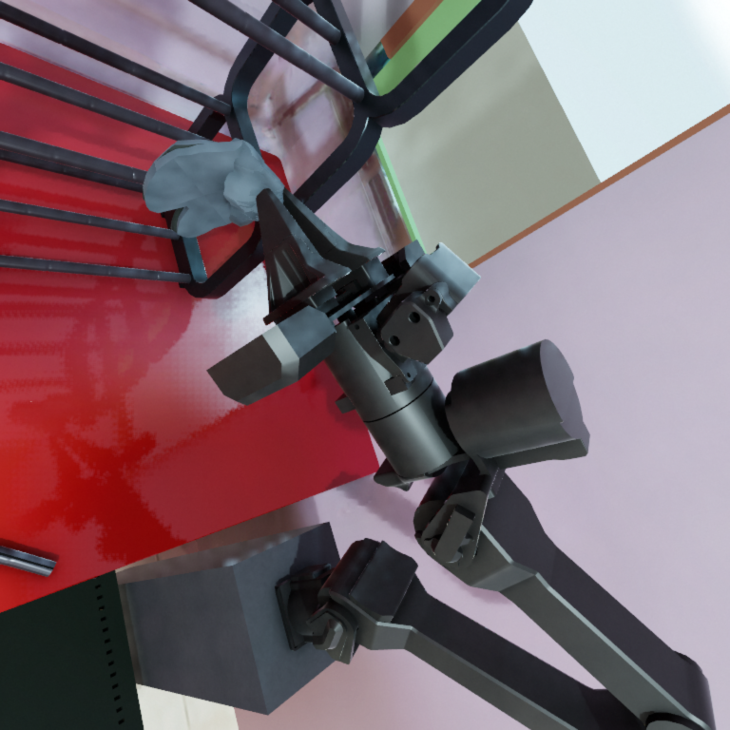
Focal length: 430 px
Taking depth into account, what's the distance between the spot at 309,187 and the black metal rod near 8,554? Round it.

Around 0.37 metres, point to point.

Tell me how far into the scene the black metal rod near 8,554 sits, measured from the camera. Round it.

0.31 metres from the camera.

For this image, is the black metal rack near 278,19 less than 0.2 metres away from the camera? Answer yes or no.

no

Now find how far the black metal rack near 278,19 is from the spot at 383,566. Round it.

About 0.51 metres, straight-line.

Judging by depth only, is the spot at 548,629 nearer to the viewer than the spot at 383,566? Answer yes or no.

yes

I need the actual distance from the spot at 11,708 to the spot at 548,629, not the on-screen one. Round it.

Straight line: 0.61 metres.

